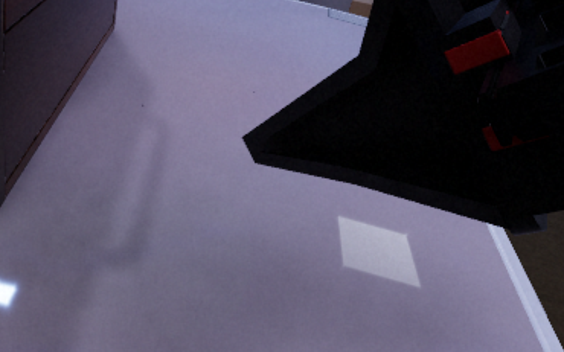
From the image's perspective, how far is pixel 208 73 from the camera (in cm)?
53.8

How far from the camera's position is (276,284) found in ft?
1.036

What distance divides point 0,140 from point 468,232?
0.353m

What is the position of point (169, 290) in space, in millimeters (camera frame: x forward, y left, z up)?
(284, 67, -65)

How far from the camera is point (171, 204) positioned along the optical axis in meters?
0.342

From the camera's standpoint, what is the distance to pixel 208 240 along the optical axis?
0.327 metres

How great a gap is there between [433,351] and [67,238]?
0.731 feet

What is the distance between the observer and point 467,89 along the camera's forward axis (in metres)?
0.100

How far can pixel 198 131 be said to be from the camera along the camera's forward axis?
43.3 centimetres

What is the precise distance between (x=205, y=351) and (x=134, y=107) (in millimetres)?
250

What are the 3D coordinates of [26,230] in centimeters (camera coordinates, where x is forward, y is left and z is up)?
(28.0, 15.7, -3.4)

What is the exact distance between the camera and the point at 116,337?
0.248m

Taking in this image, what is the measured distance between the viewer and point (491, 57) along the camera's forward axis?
9.5 cm

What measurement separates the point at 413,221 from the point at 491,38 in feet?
1.099

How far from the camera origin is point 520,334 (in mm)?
352

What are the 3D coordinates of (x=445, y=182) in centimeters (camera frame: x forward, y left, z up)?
(12.9, -3.7, -0.1)
